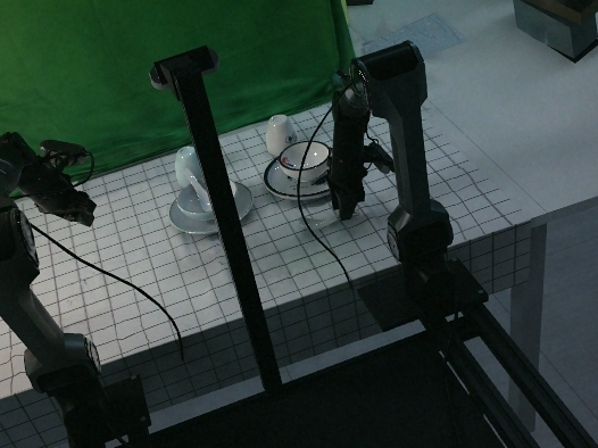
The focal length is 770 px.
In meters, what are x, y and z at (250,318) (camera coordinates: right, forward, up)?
(-0.072, 1.154, -0.142)

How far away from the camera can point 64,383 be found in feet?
3.79

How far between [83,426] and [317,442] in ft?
1.19

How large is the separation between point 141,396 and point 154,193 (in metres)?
0.56

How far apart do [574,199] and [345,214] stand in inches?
17.17

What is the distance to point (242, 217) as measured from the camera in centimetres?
155.1

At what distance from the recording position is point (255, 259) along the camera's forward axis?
147.3 cm

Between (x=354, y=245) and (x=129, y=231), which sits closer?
(x=354, y=245)

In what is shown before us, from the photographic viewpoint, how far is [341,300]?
1.41m

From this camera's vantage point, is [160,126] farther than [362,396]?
Yes

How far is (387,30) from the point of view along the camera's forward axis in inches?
84.98

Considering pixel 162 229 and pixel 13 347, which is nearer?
pixel 13 347

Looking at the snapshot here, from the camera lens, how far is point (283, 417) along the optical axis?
1.22 meters

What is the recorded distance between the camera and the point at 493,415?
3.727 feet

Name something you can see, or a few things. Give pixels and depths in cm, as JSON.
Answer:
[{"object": "plain pale bowl", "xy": [188, 195], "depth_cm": 161.5}]

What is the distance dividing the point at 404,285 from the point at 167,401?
48.5cm

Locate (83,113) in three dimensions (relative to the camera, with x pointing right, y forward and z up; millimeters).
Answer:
(-481, 1729, 248)

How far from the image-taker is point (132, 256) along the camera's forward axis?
1.54m
